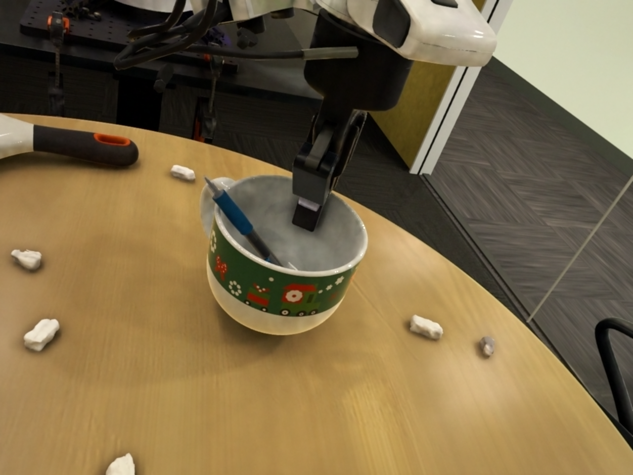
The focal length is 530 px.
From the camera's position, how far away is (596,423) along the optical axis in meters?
0.471

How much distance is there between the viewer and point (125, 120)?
86.6 cm

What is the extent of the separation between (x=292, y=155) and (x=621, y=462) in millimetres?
1995

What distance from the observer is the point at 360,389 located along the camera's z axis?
425mm

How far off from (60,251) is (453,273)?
40.5 cm

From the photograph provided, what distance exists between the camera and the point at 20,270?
42.3 cm

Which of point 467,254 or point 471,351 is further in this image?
point 467,254

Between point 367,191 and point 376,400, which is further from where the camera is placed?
point 367,191

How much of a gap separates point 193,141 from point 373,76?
374mm

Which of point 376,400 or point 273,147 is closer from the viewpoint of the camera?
point 376,400

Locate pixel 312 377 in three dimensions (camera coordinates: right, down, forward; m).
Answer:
(-0.003, 0.112, 0.421)

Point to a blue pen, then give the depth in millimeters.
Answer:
(218, 197), 374 millimeters

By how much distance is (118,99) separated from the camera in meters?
0.843

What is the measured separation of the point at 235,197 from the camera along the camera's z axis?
0.426 meters

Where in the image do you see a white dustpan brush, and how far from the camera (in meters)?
[102,153], 0.553 meters

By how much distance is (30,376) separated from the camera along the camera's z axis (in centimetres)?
35.3

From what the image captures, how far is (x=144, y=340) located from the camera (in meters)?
0.403

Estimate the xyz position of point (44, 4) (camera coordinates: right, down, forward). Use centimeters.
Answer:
(-41.1, -35.2, 79.4)

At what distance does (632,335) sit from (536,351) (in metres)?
0.427
